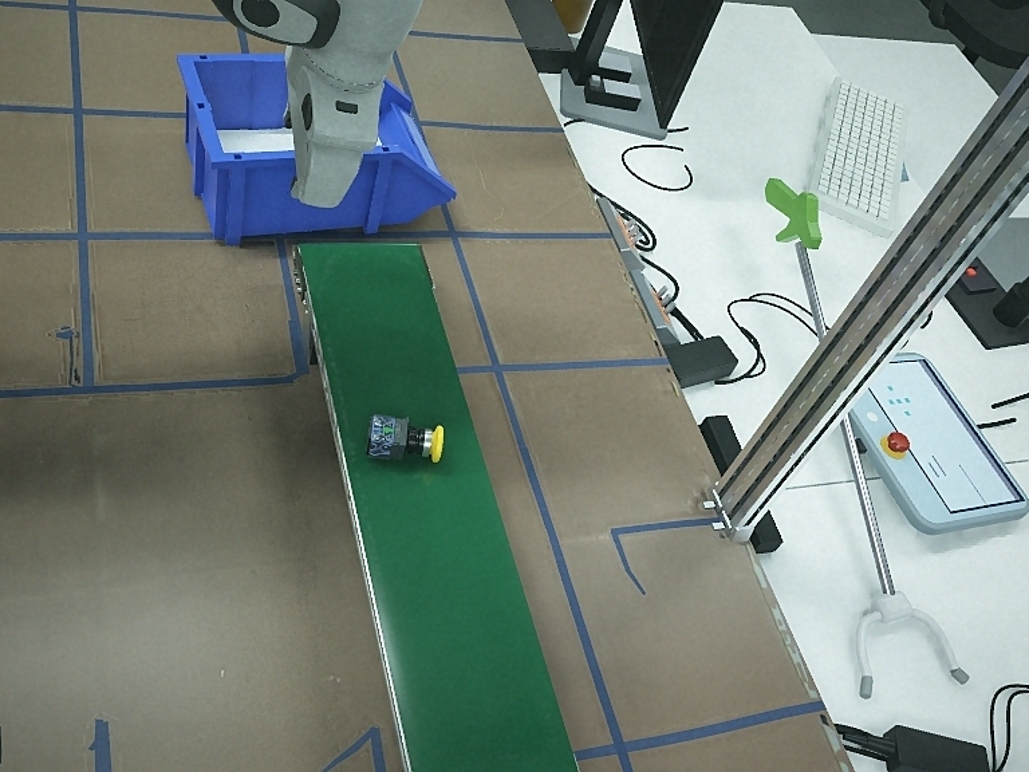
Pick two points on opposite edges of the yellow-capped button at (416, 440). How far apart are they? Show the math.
Real size: about 7.8 cm
Endpoints: (368, 435), (443, 443)
Size in pixels = sqrt((443 - 368)^2 + (443 - 435)^2) = 75 px
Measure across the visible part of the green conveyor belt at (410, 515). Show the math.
Real size: about 15.6 cm
Endpoints: (353, 532), (492, 491)
Size in pixels = sqrt((492 - 353)^2 + (532 - 491)^2) = 145 px
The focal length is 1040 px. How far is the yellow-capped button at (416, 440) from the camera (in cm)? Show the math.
Distance = focal length * real size / size in pixels = 1040 * 7.8 / 75 = 108.2 cm
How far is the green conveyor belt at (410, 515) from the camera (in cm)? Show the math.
Distance = focal length * real size / size in pixels = 1040 * 15.6 / 145 = 111.9 cm
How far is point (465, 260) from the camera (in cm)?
143.1
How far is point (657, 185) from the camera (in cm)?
177.1
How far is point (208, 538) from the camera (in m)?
1.076
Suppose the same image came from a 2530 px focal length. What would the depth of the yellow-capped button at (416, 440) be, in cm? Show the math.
Distance = focal length * real size / size in pixels = 2530 * 7.8 / 75 = 263.1 cm
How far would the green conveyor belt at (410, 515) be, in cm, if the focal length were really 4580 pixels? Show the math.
Distance = focal length * real size / size in pixels = 4580 * 15.6 / 145 = 492.7 cm
